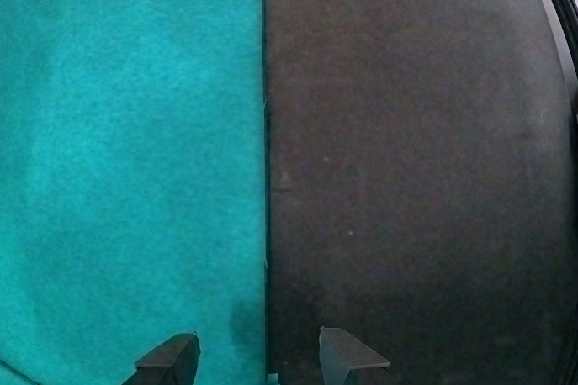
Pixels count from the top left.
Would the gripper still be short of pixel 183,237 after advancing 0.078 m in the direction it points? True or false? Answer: False
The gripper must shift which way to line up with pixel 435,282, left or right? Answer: Right
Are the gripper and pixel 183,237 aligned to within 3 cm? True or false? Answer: False
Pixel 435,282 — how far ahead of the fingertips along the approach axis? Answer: 0.033 m
